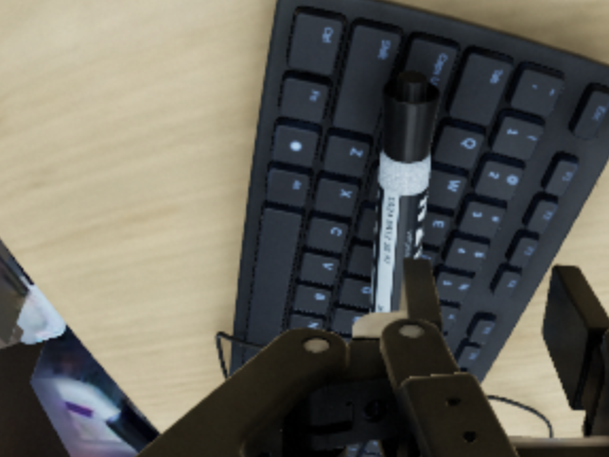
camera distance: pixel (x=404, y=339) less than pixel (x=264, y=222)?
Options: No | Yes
Yes

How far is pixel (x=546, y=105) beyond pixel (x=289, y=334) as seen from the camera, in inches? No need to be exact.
3 inches

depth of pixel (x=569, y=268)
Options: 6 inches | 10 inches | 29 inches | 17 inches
6 inches

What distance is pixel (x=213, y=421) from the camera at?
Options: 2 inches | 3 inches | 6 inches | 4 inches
4 inches

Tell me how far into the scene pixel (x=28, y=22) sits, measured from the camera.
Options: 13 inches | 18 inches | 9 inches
9 inches

